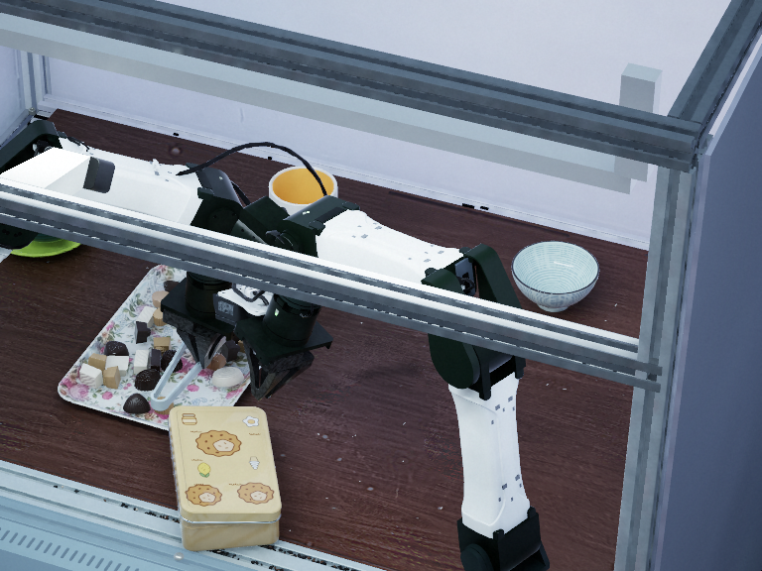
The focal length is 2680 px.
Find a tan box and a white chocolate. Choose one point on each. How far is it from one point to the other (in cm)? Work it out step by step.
Tan box: pixel (202, 534), depth ~ 312.6 cm
White chocolate: pixel (219, 380), depth ~ 336.7 cm
Offset in the image plane ~ 17.2 cm
Depth offset = 336.7 - 312.6 = 24.1 cm
Total distance = sqrt(offset in the image plane**2 + depth offset**2) = sqrt(17.2**2 + 24.1**2) = 29.6 cm
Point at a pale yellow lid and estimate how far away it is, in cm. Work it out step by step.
Position in the image: (236, 479)
Edges: (173, 470), (273, 458)
Span in the image = sqrt((273 - 173)**2 + (470 - 458)**2) = 101 px
Physical span ~ 12.3 cm
Depth = focal length * physical span / span in the image = 2680 * 12.3 / 101 = 326.4 cm
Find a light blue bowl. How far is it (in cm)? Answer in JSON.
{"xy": [544, 275], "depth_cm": 353.1}
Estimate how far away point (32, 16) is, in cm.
232.6
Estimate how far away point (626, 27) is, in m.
3.475
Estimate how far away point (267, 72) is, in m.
2.263
